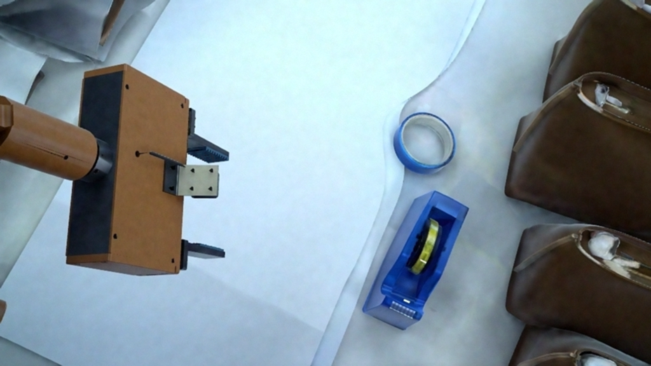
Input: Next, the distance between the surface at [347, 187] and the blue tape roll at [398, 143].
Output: Estimated: 10.4 centimeters.
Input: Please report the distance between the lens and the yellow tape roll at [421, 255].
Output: The depth is 97.8 centimeters.
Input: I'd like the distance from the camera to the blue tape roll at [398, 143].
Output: I'd say 108.8 centimeters.
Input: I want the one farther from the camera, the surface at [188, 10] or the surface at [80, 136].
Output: The surface at [188, 10] is deeper.
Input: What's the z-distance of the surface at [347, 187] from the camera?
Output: It's 108.2 centimeters away.
